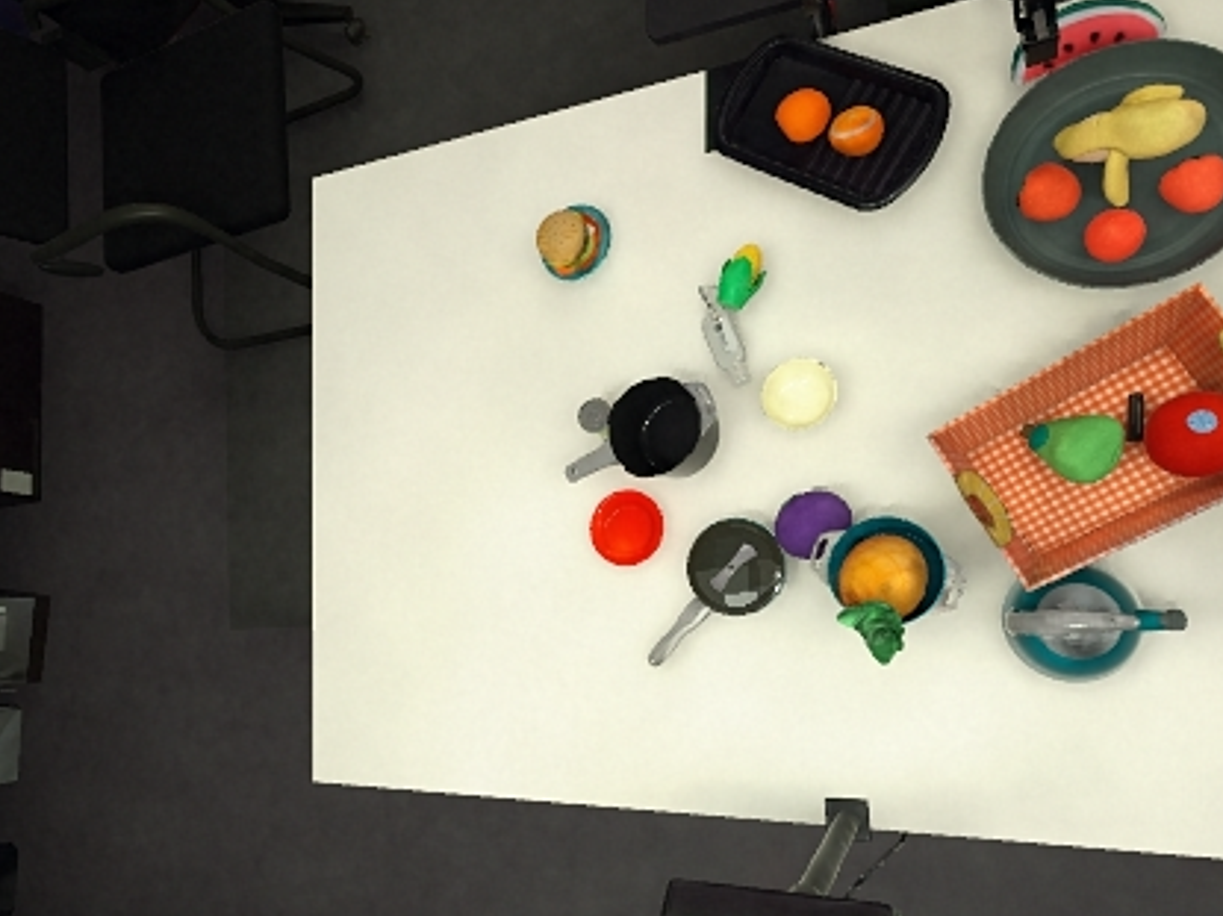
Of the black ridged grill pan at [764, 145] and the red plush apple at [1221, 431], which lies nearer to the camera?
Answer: The red plush apple
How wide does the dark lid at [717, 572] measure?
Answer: 10.9 cm
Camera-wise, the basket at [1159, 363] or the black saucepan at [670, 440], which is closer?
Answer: The basket
